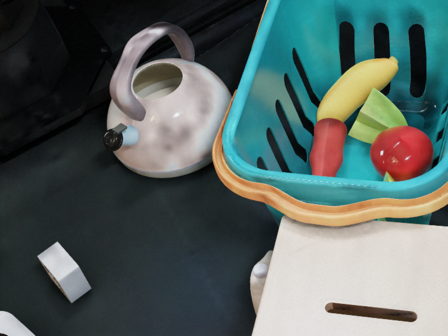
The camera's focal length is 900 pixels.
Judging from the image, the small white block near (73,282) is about 50 mm long.
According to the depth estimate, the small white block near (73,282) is 757 mm from the camera.
